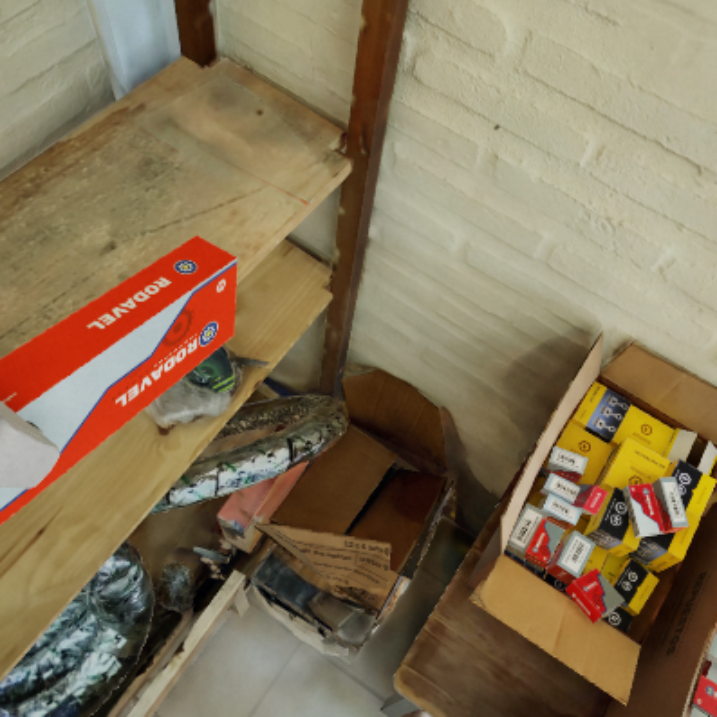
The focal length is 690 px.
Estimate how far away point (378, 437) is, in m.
1.61
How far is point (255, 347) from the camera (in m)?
1.28
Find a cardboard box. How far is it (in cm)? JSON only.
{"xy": [566, 636], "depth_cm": 90.9}
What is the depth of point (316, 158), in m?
1.00
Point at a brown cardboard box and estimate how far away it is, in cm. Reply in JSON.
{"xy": [318, 582], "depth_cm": 161.7}
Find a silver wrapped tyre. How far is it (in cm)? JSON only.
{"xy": [304, 423], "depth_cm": 142.3}
